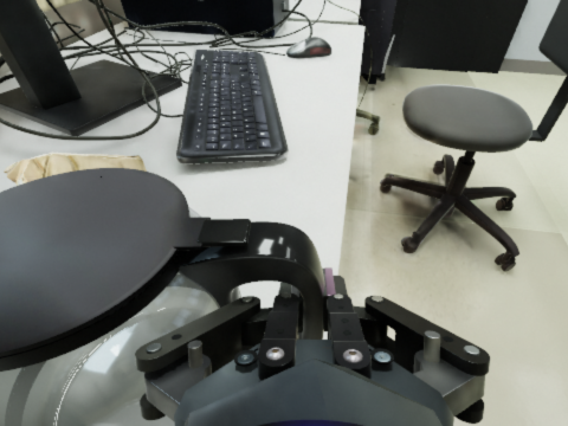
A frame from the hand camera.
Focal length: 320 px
**What's the distance to the spot at pixel [69, 128] from the camera position?
(A) 33.3 cm (B) 87.4 cm (C) 53.9 cm**
C

**nearer the camera? the computer mouse @ [305, 52] or the black computer monitor @ [52, 79]
(A) the black computer monitor (B) the computer mouse**
A

**Find the distance between the black keyboard @ [243, 126] and the camera.
(A) 52.6 cm (B) 24.4 cm**
A

**What depth does the camera see the spot at pixel [202, 11] at?
(A) 91.8 cm (B) 153.9 cm**
A

**Which one is closer up, the spot at pixel [240, 307] or the spot at pixel [395, 423]?
(A) the spot at pixel [240, 307] (B) the spot at pixel [395, 423]**
B

**Which object, the spot at pixel [66, 326] or the spot at pixel [341, 380], has more distance to the camera?
(A) the spot at pixel [341, 380] (B) the spot at pixel [66, 326]**
B

**I want to know how far the spot at pixel [395, 423] is from the black keyboard @ [243, 126].
(A) 50.5 cm (B) 33.3 cm (C) 76.5 cm (D) 22.0 cm**
A

